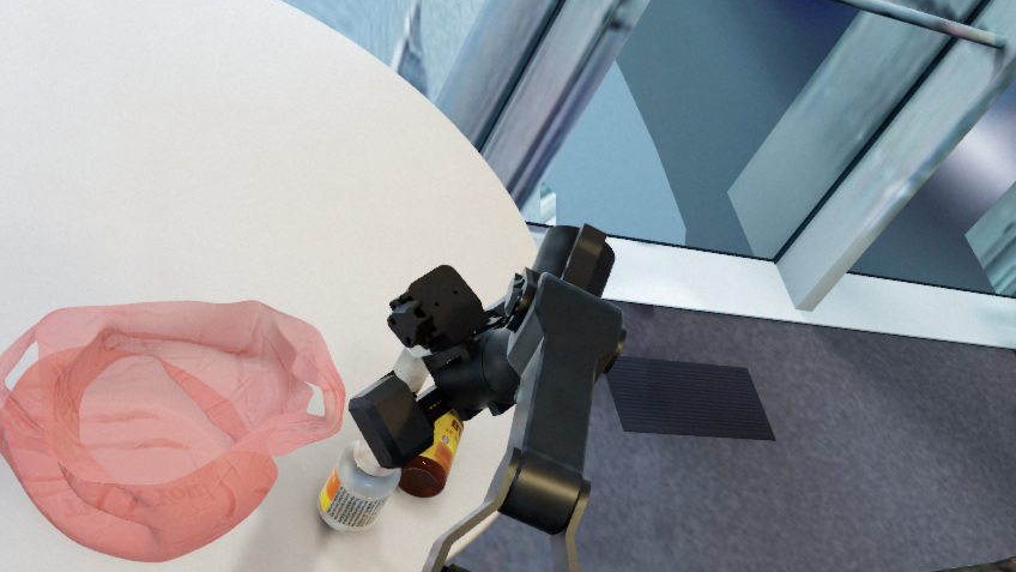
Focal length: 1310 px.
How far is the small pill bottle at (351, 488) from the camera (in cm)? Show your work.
Physical span ~ 5.3 cm
Edge pixels: (330, 476), (382, 507)
Span in the image = sqrt((382 - 330)**2 + (507 - 476)**2) = 61 px
Depth = focal length * physical span / span in the image = 1310 * 5.3 / 61 = 113.8 cm
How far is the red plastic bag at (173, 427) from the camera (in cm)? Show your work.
Physical span ~ 20.8 cm
Edge pixels: (173, 301), (173, 558)
Span in the image = 558 - 301 = 257 px
Depth = focal length * physical span / span in the image = 1310 * 20.8 / 257 = 106.0 cm
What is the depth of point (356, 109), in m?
1.544
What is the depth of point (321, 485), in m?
1.201
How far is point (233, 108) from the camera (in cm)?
144.9
